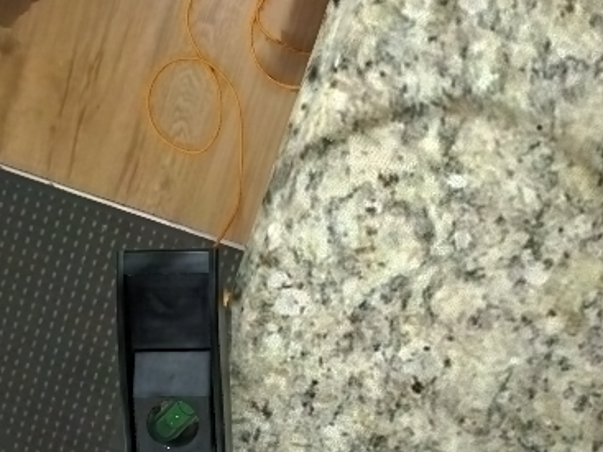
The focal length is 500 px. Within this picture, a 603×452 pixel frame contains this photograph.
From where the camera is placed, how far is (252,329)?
208 millimetres

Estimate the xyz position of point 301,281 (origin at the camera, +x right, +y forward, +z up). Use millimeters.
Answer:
(0, 203, -21)

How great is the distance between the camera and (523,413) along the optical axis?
0.212m

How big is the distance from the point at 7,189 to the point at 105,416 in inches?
21.76

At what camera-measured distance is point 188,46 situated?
0.999m

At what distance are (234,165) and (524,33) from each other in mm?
897

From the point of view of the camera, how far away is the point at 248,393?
21.4 cm

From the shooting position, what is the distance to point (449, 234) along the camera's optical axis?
198mm

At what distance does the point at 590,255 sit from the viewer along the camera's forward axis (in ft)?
0.649

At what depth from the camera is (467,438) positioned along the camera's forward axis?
215 millimetres

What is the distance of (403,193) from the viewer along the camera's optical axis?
0.195m

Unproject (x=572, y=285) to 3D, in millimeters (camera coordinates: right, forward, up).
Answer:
(108, 201, -23)

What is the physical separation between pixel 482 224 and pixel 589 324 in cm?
6.0

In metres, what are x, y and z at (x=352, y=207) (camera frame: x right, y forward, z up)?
(0.020, 0.196, 0.008)

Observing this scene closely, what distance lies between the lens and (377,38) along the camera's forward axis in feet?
0.599
